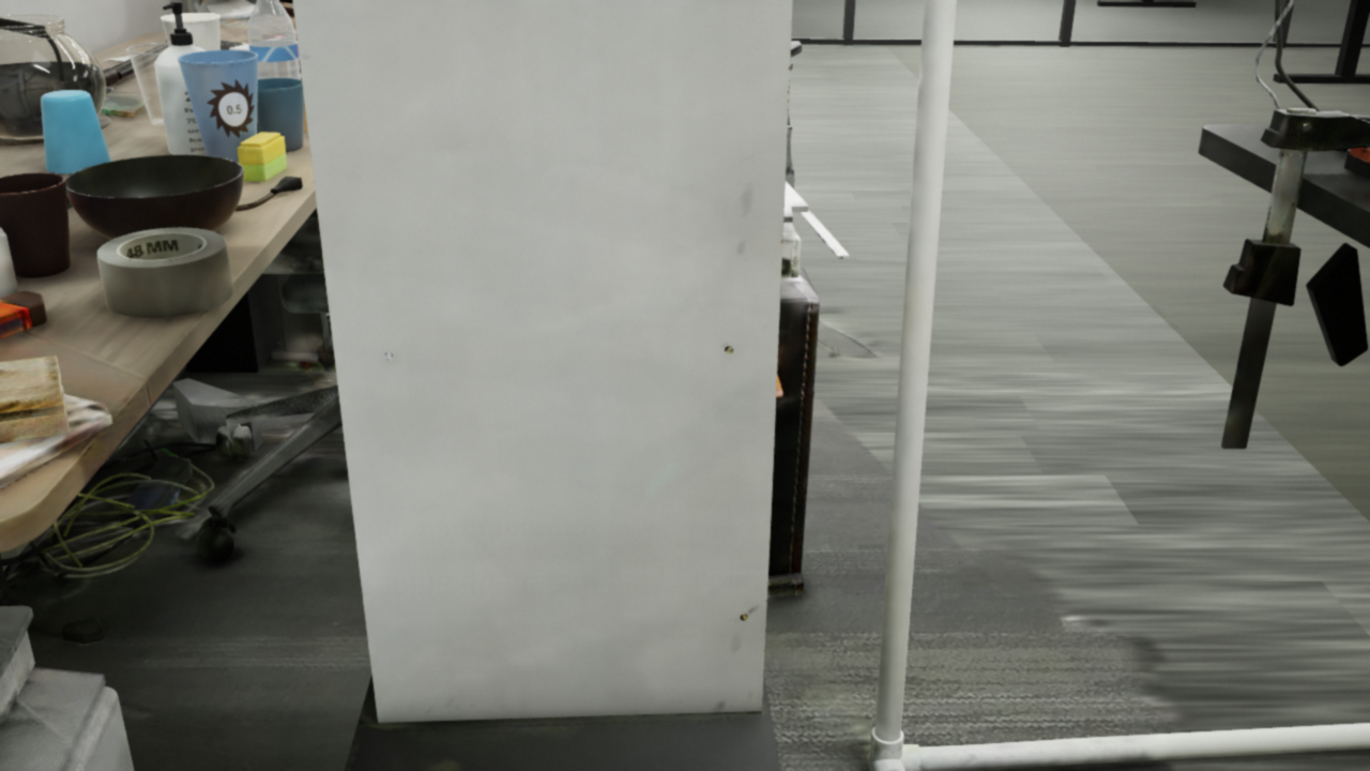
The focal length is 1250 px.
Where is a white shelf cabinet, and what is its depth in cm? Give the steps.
Position in the image: (614, 260)
Edges: (335, 361), (778, 361)
Span in the image = 778 − 335 = 443 px
Actual span ≈ 29.5 cm
Distance from the camera = focal length × actual span / span in the image = 1250 × 29.5 / 443 = 83.2 cm
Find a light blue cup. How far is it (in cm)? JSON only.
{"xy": [73, 146], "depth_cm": 151.0}
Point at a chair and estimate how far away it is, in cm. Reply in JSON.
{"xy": [323, 403], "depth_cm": 224.6}
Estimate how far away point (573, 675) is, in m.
0.941
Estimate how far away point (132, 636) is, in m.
1.854
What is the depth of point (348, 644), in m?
1.843
